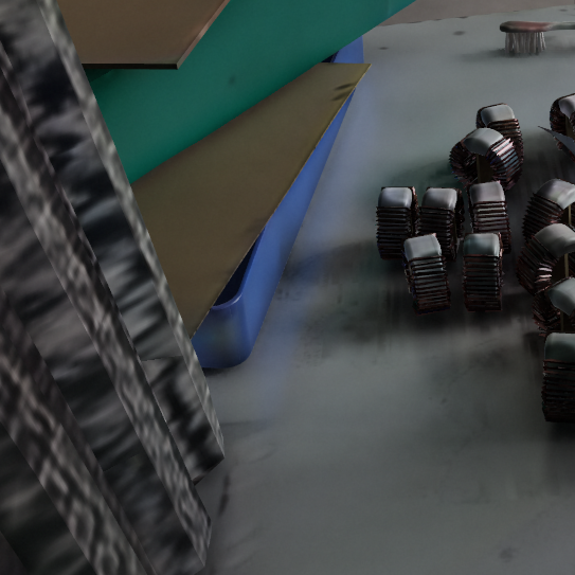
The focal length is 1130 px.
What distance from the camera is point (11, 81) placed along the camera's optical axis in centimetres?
35.8

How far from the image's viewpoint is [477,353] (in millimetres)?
494

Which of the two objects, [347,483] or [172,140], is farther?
[172,140]

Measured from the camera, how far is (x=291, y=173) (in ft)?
1.810

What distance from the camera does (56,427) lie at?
0.334 metres

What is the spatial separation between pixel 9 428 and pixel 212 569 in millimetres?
139

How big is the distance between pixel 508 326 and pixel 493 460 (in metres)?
0.081

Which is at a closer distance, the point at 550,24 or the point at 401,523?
the point at 401,523

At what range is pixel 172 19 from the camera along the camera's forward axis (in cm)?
52.9

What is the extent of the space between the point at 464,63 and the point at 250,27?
7.33 inches

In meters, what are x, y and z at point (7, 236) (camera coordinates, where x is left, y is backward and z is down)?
(0.083, -0.335, -0.015)

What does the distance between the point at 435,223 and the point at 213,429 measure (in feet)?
0.492

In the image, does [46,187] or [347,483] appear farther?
[347,483]

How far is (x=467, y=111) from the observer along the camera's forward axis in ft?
2.189

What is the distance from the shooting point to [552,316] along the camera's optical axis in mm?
478

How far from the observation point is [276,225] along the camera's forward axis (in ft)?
1.797

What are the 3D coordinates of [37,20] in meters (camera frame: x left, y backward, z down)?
(0.080, -0.358, -0.086)

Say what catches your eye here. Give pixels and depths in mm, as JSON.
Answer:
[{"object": "cardboard", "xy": [192, 187], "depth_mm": 553}, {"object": "inductor", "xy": [480, 251], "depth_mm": 494}]
